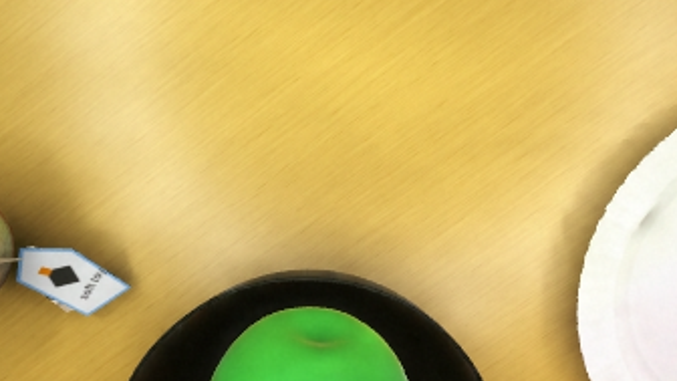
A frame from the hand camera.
[request] What's the camera depth reading for the point at (266, 190), in cm?
[reply] 24.1 cm
[request] How far is the point at (178, 9) from me, looking through this camera, in cm?
[reply] 22.6 cm
[request] Depth reading at the point at (41, 289), in cm?
[reply] 22.7 cm
[request] How far away from the viewer does the point at (520, 375) sit, in cm?
[reply] 26.0 cm
[request] The point at (266, 190) from the point at (520, 375), distance, in cm?
[reply] 18.2 cm
[request] Find the distance between the point at (327, 172) and the camera. [cm]
[reply] 24.0 cm
[request] camera to the point at (383, 250) distance pls
[cm]
[reply] 24.8 cm
[request] Would you say the point at (426, 285) lies more than 60 cm from where the camera is? Yes or no?
[reply] No
